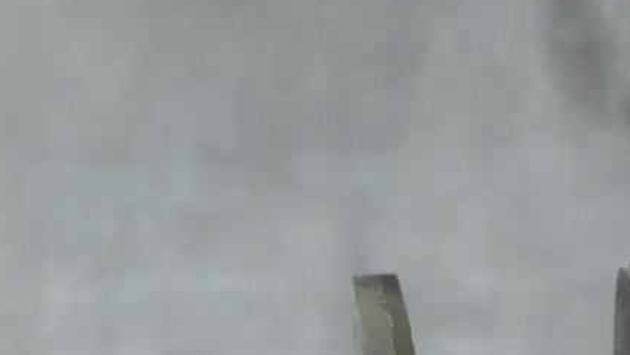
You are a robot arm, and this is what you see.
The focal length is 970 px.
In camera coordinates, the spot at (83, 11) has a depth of thirty centimetres.
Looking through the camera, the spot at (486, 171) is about twenty-six centimetres away.
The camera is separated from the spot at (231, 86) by twenty-eight centimetres.
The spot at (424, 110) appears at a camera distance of twenty-seven centimetres.
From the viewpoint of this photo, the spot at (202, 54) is twenty-nine centimetres away.
